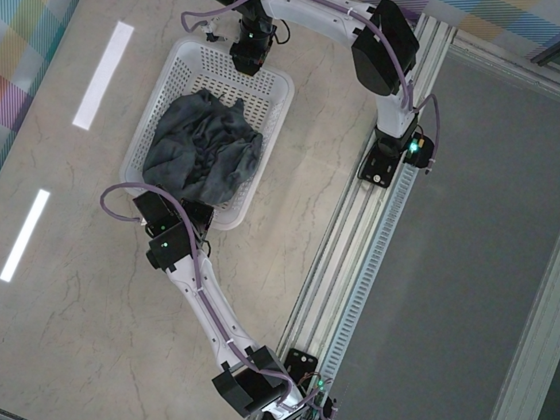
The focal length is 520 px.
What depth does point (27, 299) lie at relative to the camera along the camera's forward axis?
3.671 feet

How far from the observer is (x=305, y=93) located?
119.0 cm

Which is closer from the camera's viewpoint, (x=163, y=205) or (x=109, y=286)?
(x=163, y=205)

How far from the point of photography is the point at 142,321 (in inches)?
44.69

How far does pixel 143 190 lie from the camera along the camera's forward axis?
3.489ft

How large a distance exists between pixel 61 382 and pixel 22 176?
45.5cm

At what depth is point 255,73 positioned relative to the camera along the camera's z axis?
109.8 cm

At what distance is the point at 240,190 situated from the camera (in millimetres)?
1125

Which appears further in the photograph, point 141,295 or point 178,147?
point 141,295

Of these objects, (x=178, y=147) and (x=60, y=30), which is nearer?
(x=178, y=147)

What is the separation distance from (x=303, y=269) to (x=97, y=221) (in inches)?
18.33

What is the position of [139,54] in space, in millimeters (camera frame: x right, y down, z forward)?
(-314, -350, 1166)

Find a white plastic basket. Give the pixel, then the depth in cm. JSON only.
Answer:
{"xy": [274, 123], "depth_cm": 107.3}

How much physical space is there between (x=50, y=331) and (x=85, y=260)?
0.17 meters

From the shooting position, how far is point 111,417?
1.12m

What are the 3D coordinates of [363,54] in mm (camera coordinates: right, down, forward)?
(123, -227, 763)

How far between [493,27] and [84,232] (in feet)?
3.32

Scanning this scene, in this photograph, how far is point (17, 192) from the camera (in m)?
1.13
